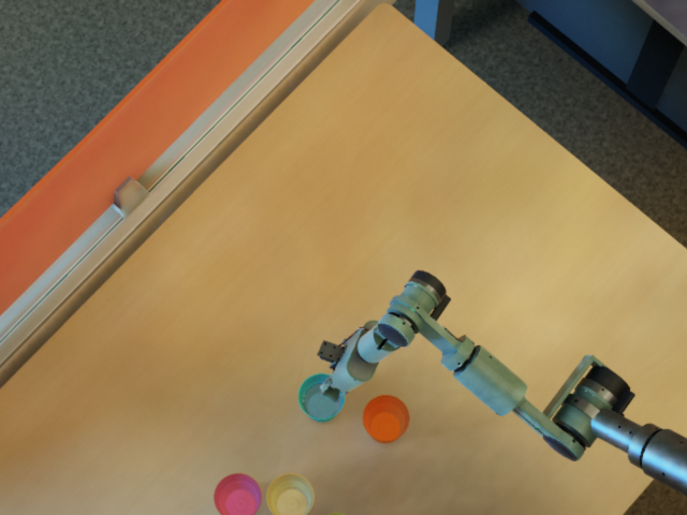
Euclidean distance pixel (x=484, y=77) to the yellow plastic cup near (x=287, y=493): 4.4 ft
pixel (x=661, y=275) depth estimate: 9.3 ft
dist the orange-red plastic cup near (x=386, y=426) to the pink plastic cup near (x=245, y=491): 0.9 ft
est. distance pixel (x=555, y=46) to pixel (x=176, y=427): 4.8 ft
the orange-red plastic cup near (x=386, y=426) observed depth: 9.1 ft
